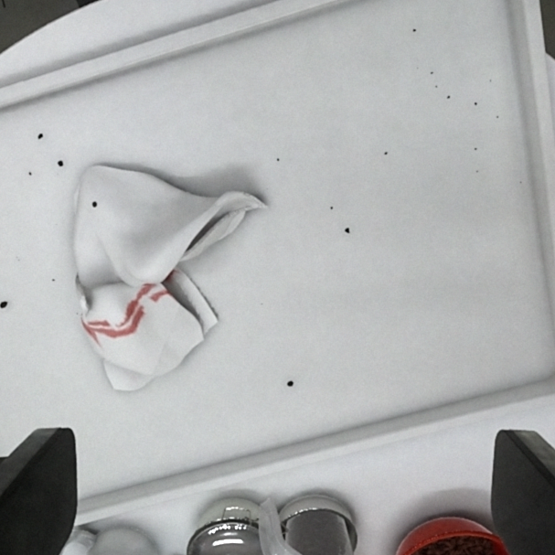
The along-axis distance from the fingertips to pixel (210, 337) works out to 16.2 in.
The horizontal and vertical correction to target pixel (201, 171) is 2.9 in to the left and 2.2 in up.
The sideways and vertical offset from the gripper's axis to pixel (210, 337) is 2.9 in to the left and 4.5 in down.
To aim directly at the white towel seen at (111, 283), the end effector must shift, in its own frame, down.
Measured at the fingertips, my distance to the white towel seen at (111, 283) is 14.8 in.
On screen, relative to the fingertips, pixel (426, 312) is higher.
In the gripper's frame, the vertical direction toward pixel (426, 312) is down.
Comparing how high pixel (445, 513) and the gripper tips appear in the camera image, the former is lower.
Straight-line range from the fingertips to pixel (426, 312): 17.7 in.
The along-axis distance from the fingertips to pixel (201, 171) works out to 15.1 in.
